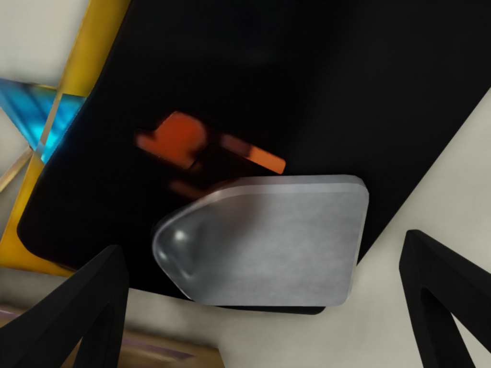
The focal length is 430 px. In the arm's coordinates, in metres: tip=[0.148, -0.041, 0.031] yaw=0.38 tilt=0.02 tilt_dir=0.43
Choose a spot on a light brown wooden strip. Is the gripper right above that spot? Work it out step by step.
Light brown wooden strip: at (15, 170)
Spot straight below the gripper: (260, 242)
Error right in the image ≈ -0.066 m
Error up in the image ≈ 0.021 m
Image right, in the arm's axes = (cos(yaw), sin(yaw)) = (cos(0.38), sin(0.38)) = (0.929, 0.371)
Image up, in the arm's axes = (-sin(yaw), cos(yaw)) = (-0.371, 0.929)
Move = error right × image right + error up × image up = -0.066 × (0.929, 0.371) + 0.021 × (-0.371, 0.929) = (-0.069, -0.005) m
Target = tip + move = (0.148, -0.041) + (-0.069, -0.005) = (0.079, -0.046) m
Distance to move = √((-0.069)² + (-0.005)²) = 0.069 m
Lined up (within 0.02 m)? 0.069 ≥ 0.02, so no
